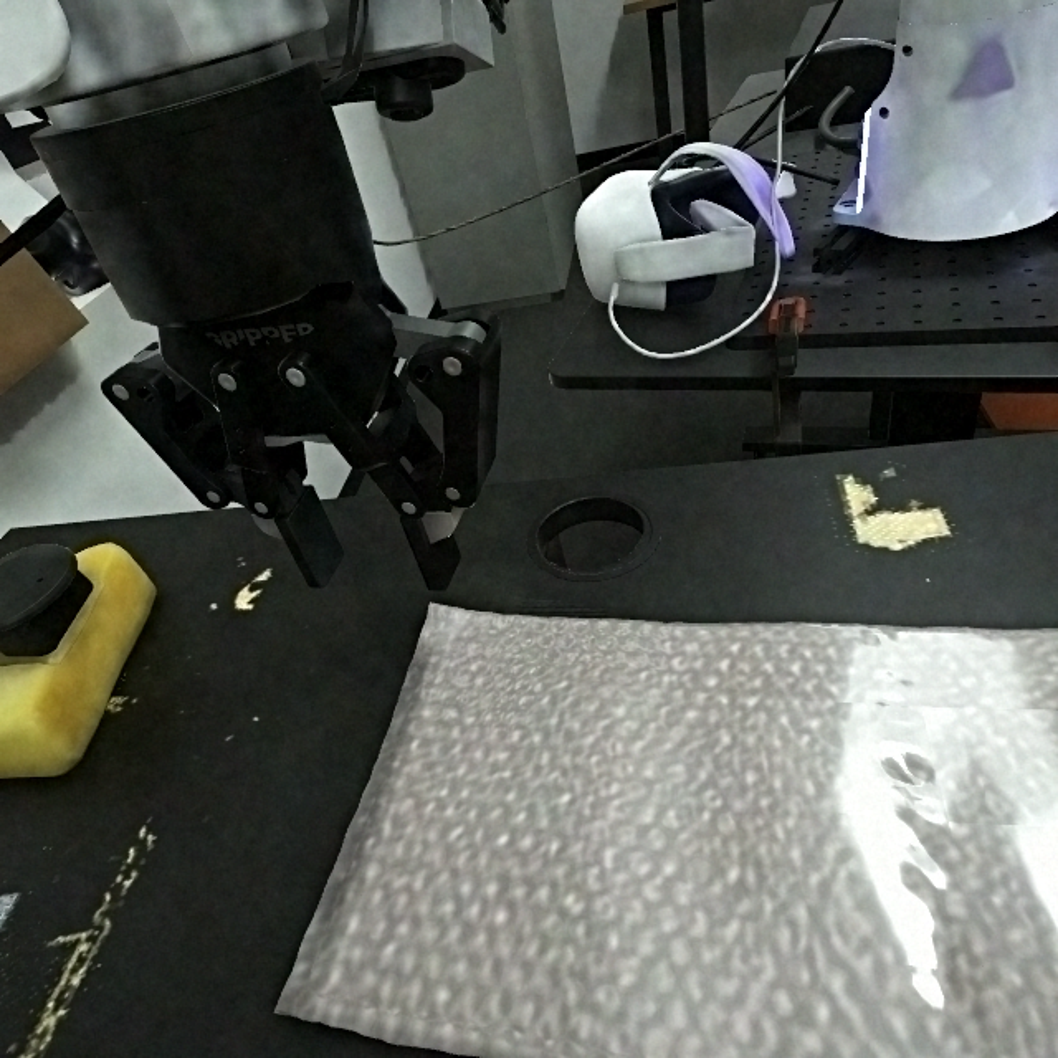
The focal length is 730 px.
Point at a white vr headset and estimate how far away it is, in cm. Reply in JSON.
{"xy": [645, 233], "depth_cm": 62.2}
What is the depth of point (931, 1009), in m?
0.249
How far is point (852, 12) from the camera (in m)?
1.067
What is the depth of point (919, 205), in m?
0.564
